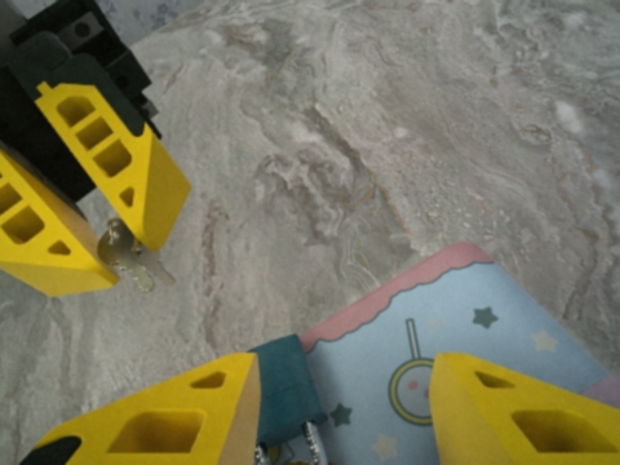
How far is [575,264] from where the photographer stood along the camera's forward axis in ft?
0.885

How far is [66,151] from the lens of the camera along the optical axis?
0.211 meters

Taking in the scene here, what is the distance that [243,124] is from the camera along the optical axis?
0.427m

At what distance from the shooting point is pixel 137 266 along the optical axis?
0.157 meters

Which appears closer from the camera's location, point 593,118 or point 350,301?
point 350,301

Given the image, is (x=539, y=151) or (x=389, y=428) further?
(x=539, y=151)

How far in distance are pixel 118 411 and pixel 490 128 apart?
0.330m

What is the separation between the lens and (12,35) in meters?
0.185

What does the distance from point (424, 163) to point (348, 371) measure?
23.4 centimetres

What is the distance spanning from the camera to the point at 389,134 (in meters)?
0.369

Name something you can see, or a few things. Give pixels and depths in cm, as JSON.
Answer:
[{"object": "key", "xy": [118, 255], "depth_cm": 16.2}]

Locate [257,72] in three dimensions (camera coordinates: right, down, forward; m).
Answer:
(-0.050, -0.154, 0.468)

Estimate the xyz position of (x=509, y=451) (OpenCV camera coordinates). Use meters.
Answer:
(0.026, 0.029, 0.064)

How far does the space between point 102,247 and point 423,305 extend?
10.7 centimetres

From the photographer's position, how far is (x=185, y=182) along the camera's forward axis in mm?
187

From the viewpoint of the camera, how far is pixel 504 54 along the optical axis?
0.385 meters

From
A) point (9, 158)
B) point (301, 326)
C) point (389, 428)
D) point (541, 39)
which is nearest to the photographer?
point (389, 428)

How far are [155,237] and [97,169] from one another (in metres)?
0.029
